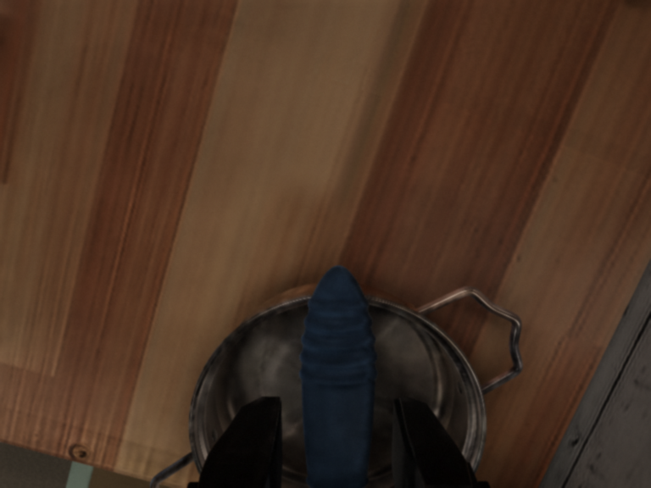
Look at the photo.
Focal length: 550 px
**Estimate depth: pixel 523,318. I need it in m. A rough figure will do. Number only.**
0.21

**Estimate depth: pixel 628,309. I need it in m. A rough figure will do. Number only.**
0.20

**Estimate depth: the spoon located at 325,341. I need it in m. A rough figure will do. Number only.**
0.16

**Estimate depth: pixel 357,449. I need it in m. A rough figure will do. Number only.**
0.16

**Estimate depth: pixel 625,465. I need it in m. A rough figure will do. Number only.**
0.18

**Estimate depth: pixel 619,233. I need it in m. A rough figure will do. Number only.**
0.20

